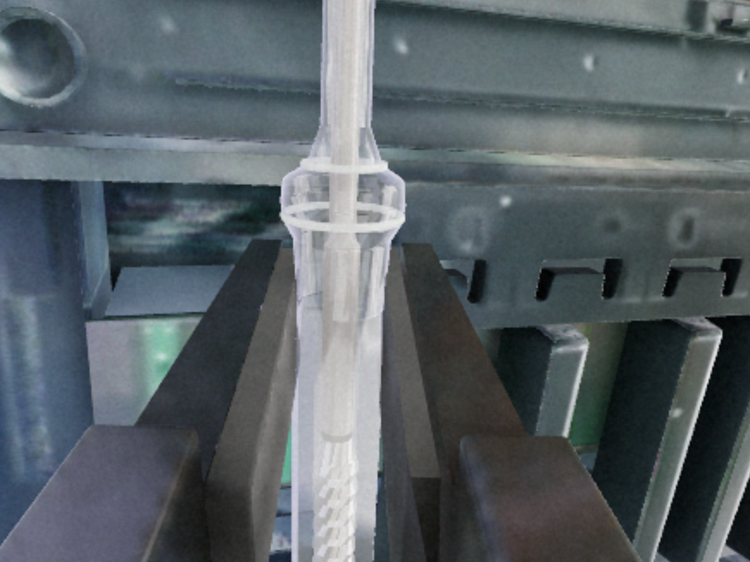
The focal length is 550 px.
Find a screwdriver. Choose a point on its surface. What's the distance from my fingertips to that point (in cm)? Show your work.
Where the fingertips would meet: at (340, 294), depth ~ 7.7 cm
Screwdriver: at (333, 530), depth ~ 7.1 cm
Ahead = object depth - fingertip depth = 7.1 - 7.7 = -0.6 cm
Right of the fingertips ~ -0.1 cm
Down from the fingertips ~ 3.0 cm
Straight-line distance = sqrt(ahead**2 + right**2 + down**2) = sqrt((-0.6)**2 + (-0.1)**2 + 3.0**2) = 3.1 cm
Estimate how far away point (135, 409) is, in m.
0.136
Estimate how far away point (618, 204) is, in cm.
13.2
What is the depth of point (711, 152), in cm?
15.9
